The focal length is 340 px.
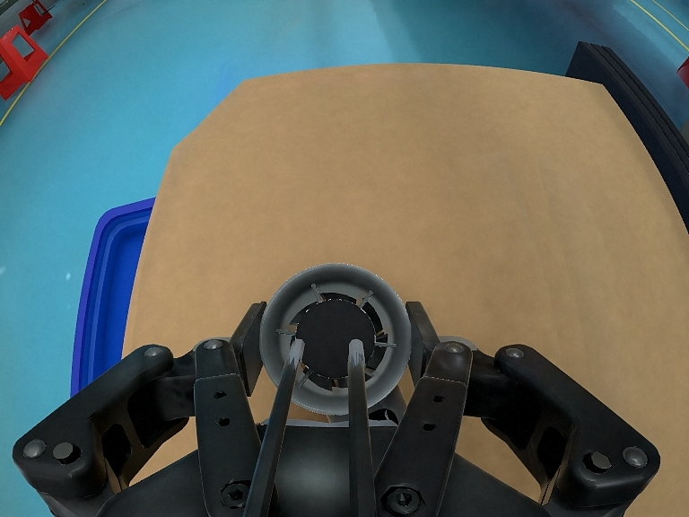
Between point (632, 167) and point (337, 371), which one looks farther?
point (632, 167)

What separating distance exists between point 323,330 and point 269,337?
2.1 centimetres

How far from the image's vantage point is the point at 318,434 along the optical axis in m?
0.06

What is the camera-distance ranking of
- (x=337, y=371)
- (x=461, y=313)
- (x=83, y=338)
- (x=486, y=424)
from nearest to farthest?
(x=486, y=424) < (x=337, y=371) < (x=461, y=313) < (x=83, y=338)

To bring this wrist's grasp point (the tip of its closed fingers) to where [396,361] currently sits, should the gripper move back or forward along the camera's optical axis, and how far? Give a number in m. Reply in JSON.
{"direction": "back", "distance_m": 0.020}

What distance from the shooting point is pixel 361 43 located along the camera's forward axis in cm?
101.0

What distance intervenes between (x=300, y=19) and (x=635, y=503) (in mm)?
1581

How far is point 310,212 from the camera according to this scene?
0.22 metres

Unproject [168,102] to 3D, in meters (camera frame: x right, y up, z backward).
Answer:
(-0.609, 0.538, -0.974)

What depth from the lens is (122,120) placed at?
0.97m

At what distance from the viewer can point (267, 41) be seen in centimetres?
107.8

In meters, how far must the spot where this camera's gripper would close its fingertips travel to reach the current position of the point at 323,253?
0.07

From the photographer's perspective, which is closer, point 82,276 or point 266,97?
point 266,97

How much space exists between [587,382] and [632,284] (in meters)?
0.09

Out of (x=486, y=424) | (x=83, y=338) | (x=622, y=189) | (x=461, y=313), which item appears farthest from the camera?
(x=83, y=338)

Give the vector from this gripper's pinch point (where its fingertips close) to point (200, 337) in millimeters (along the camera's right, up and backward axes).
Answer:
(-83, -21, -44)

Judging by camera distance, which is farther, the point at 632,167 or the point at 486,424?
the point at 632,167

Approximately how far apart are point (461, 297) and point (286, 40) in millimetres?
1241

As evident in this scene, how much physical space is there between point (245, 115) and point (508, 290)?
24.9 centimetres

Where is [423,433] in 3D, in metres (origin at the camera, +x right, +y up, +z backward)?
(0.015, -0.032, -0.055)

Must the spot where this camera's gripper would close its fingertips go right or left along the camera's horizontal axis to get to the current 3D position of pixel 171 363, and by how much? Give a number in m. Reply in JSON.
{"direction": "left", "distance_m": 0.047}

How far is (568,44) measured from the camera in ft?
3.29

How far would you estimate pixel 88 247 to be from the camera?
74.3 cm

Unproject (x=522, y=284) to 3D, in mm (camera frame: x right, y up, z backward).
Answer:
(110, -16, -189)

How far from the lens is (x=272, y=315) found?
127 millimetres

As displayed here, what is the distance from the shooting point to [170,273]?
207 millimetres

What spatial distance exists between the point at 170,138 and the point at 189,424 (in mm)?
956
